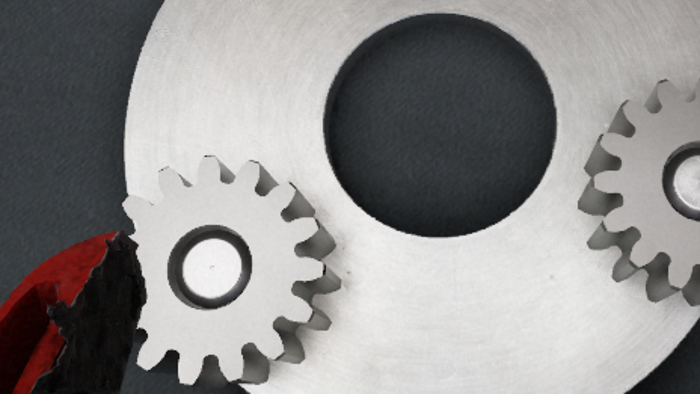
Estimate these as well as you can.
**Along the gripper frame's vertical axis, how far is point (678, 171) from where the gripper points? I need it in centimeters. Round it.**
down by 3 centimeters

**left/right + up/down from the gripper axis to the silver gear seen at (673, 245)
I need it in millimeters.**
right by 41 millimeters, down by 43 millimeters

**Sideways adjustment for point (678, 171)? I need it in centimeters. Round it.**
right by 4 centimeters

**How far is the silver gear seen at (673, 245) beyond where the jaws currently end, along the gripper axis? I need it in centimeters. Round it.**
6 centimeters

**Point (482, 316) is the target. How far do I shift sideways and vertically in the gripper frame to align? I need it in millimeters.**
right by 6 millimeters, down by 69 millimeters

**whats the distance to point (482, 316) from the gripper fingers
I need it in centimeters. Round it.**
10 centimeters

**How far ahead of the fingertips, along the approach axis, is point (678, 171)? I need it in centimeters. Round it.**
7 centimeters

